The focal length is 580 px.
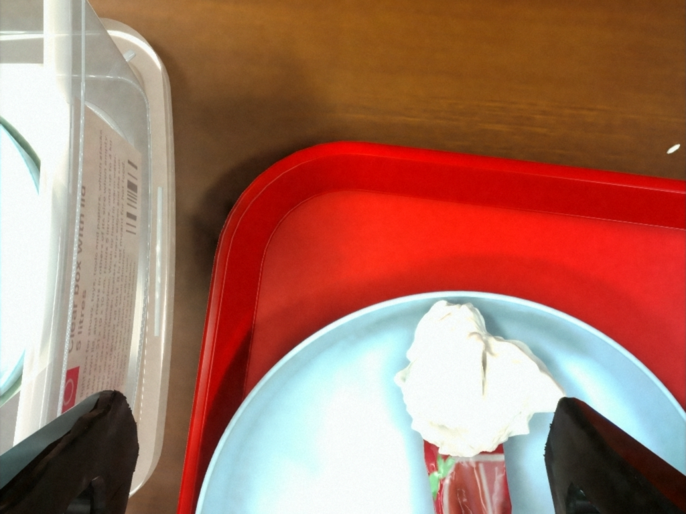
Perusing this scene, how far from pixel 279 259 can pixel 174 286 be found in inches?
1.74

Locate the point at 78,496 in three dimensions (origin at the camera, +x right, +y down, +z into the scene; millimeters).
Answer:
(-39, 35, 85)

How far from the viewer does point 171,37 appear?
0.782 ft

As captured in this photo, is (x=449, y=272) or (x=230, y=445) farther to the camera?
(x=449, y=272)

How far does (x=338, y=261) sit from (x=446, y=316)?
0.169ft

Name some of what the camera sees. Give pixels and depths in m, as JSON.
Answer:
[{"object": "crumpled white tissue", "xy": [468, 392], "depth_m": 0.184}]

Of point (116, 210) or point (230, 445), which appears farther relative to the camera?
point (230, 445)

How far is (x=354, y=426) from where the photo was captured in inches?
8.64

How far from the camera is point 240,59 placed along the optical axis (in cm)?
23.7

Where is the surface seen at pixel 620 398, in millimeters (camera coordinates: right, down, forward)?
(104, 53, 216)

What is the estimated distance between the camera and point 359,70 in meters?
0.236

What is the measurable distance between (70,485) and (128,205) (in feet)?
0.408

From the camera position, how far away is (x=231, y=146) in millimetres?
235

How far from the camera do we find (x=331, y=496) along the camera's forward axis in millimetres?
218

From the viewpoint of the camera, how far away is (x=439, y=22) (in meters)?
0.237

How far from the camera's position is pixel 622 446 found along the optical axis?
0.256 ft

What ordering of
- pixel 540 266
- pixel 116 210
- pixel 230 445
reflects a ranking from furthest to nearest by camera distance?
pixel 540 266 > pixel 230 445 > pixel 116 210

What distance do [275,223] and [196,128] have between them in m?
0.052
